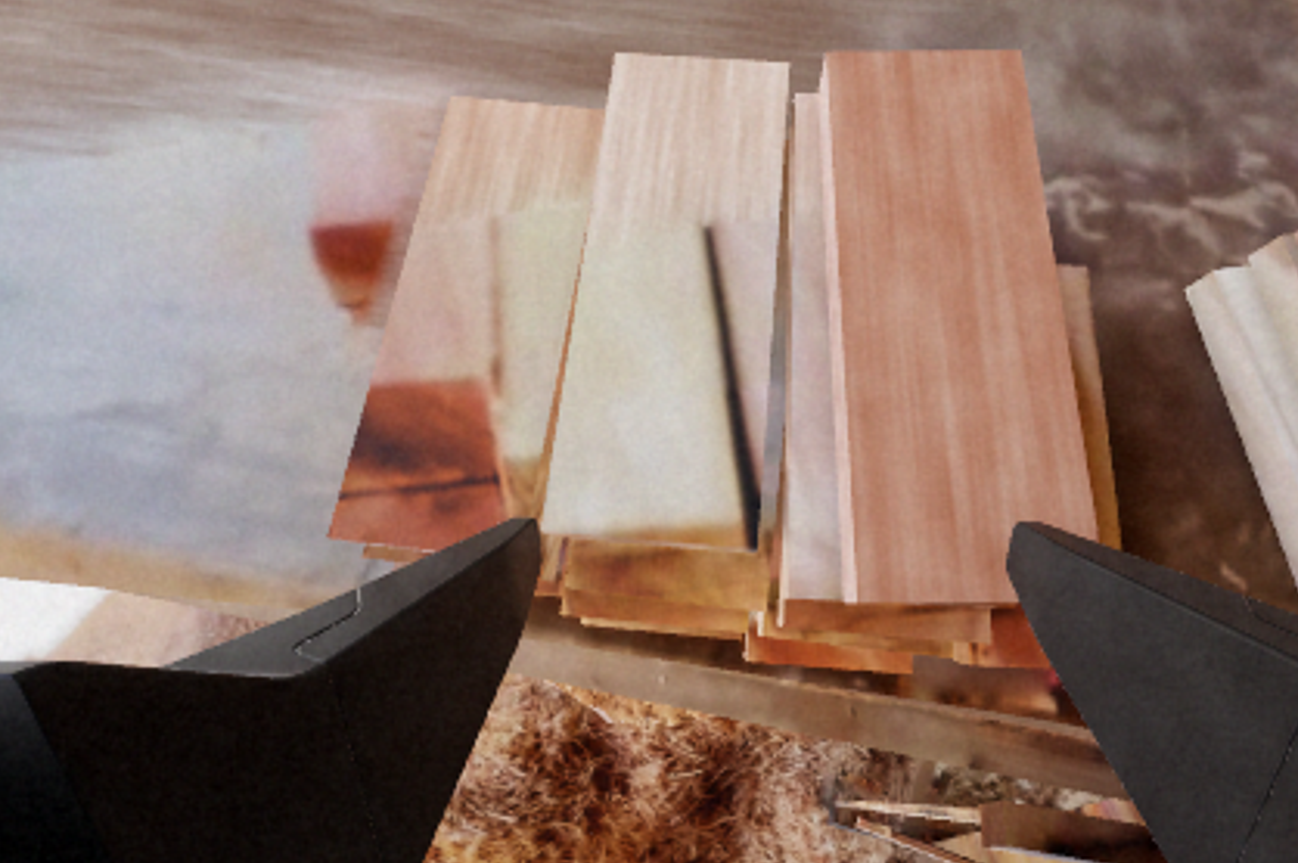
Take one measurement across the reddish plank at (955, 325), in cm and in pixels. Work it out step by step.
Real size ≈ 7.5 cm
Edges: (829, 332), (1065, 320)
Size in the image = √((1065 - 829)² + (332 - 320)²) = 236 px
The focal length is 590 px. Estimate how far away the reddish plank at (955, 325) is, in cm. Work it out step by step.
Distance = focal length × real size / size in the image = 590 × 7.5 / 236 = 18.8 cm
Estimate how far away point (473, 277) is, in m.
0.242
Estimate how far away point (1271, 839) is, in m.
0.062
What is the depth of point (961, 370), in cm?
18.8
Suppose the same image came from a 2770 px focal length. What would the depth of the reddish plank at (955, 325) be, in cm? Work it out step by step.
Distance = focal length × real size / size in the image = 2770 × 7.5 / 236 = 88.0 cm
